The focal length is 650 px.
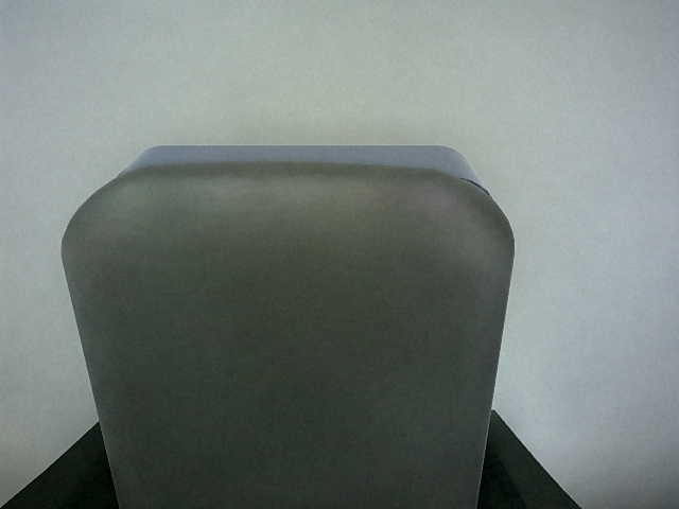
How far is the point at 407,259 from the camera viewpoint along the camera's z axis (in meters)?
0.075

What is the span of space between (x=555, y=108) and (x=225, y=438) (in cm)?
9.5

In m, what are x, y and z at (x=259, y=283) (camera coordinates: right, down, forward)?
(-0.009, 0.003, 0.076)

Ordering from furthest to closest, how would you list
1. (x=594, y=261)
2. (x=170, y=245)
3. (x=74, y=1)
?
(x=594, y=261), (x=74, y=1), (x=170, y=245)

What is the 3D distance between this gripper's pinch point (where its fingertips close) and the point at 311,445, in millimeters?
33

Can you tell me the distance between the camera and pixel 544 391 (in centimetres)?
16.9

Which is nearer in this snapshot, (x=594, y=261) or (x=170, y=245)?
(x=170, y=245)

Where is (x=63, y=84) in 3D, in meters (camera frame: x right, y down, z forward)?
(-0.056, -0.035, 0.132)

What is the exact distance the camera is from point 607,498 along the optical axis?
0.615 feet

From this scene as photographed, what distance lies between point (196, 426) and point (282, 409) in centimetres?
1.2

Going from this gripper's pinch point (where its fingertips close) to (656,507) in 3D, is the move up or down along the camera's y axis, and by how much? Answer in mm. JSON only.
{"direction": "down", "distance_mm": 36}

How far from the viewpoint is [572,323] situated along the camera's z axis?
0.524 feet

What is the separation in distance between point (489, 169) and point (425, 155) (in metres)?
0.054

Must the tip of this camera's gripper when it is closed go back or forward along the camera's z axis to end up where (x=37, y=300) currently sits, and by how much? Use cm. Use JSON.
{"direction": "forward", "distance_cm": 3.6}

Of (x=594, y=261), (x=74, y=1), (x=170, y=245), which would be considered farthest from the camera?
(x=594, y=261)

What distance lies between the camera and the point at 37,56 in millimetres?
129

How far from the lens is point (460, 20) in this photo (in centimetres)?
12.7

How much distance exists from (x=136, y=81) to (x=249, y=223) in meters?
0.073

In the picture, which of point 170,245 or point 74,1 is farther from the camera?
point 74,1

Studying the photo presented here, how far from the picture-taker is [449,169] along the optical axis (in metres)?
0.086

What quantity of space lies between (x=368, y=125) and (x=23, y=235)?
0.082 m

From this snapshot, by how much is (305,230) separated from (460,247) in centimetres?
1.8

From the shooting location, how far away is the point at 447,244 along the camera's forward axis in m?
0.074

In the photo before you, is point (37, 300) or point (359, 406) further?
point (37, 300)

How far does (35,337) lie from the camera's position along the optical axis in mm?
159

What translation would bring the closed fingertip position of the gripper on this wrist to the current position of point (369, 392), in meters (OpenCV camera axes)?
(0.010, -0.020, -0.035)

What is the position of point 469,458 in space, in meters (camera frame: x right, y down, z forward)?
(0.018, 0.028, 0.090)
